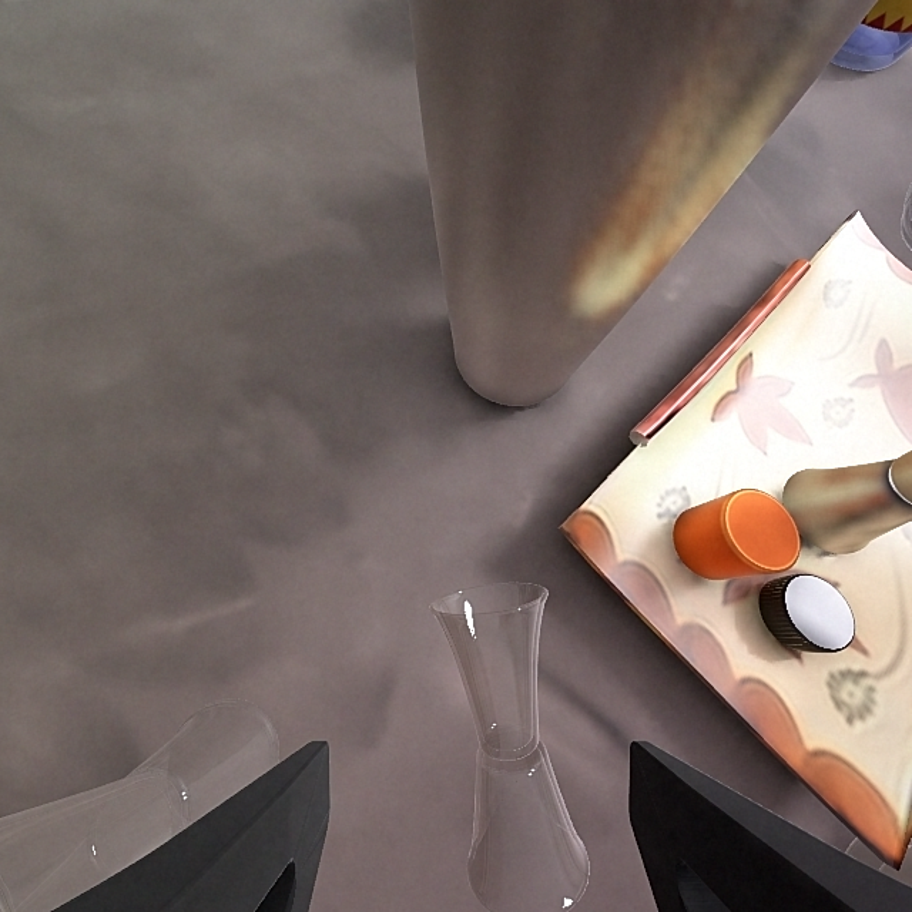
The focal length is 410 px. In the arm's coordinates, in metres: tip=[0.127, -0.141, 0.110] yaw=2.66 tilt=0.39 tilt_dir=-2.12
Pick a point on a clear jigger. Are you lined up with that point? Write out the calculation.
Clear jigger: pixel (537, 838)
Going straight down, the gripper lands at: (458, 672)
Gap right in the image ≈ 0.024 m
Gap up in the image ≈ -0.041 m
Image right, in the arm's axes = (cos(yaw), sin(yaw)) = (cos(2.66), sin(2.66)) = (-0.886, 0.463)
Image up, in the arm's axes = (-sin(yaw), cos(yaw)) = (-0.463, -0.886)
Move = gap right * image right + gap up * image up = 0.024 * (-0.886, 0.463) + (-0.041) * (-0.463, -0.886) = (-0.002, 0.047) m
Target = tip + move = (0.127, -0.141) + (-0.002, 0.047) = (0.125, -0.094) m
Length of the move = sqrt((-0.002)^2 + 0.047^2) = 0.047 m
Lined up (within 0.02 m)? 0.047 >= 0.02, so no
